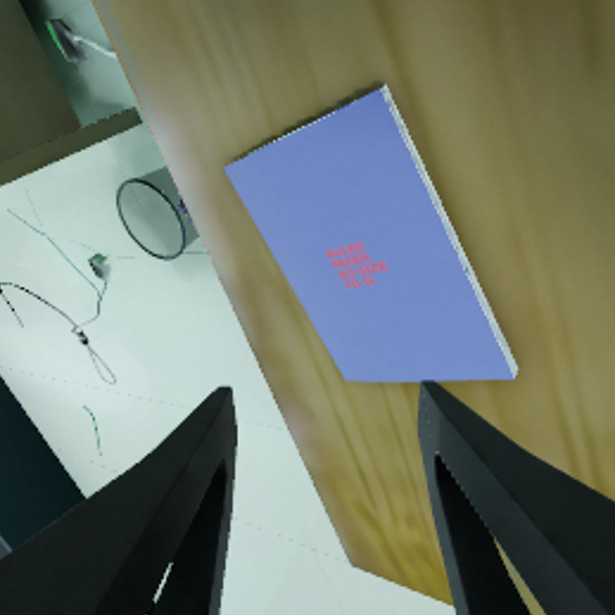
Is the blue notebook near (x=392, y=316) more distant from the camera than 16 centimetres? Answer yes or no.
Yes.
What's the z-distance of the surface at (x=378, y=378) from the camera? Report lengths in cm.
42.6 centimetres.
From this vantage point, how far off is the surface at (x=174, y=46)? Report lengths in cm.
33.9 centimetres.
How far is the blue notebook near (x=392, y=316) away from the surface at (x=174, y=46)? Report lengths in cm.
25.2 centimetres.
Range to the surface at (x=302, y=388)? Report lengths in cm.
50.4 centimetres.
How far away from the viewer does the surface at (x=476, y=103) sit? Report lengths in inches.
10.5 inches.
